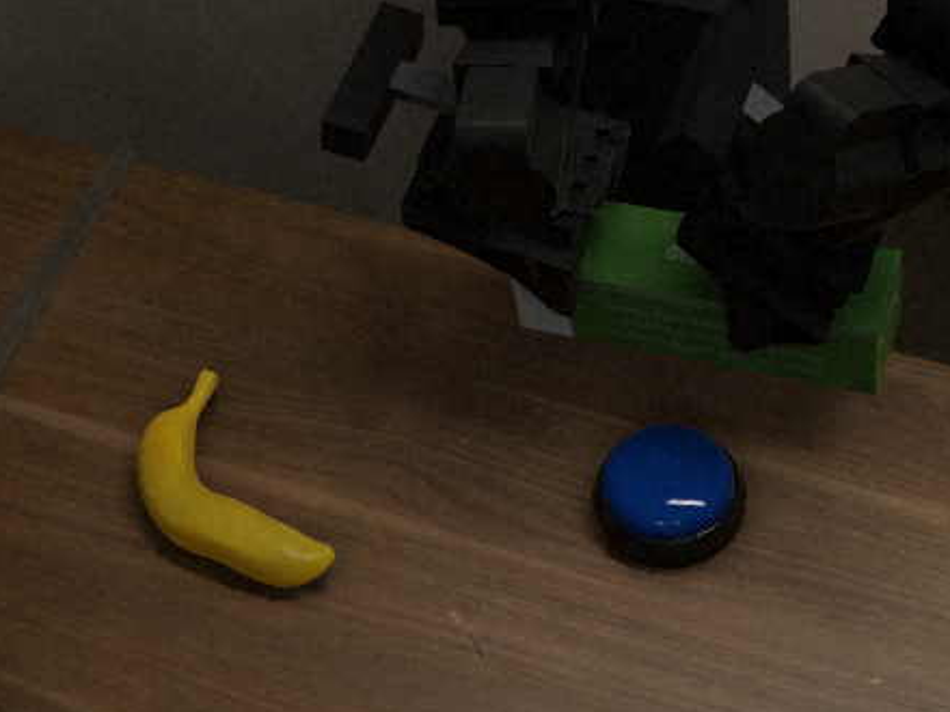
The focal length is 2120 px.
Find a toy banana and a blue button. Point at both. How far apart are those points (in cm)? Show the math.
Toy banana: at (236, 542), depth ≈ 122.1 cm
Blue button: at (666, 499), depth ≈ 118.6 cm
Gap in the image plane ≈ 24.4 cm
Depth gap = 122.1 - 118.6 = 3.5 cm
Distance = √(gap in the image plane² + depth gap²) = √(24.4² + 3.5²) = 24.6 cm
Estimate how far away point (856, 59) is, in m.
0.997
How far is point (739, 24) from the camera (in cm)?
106.7
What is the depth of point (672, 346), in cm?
120.6
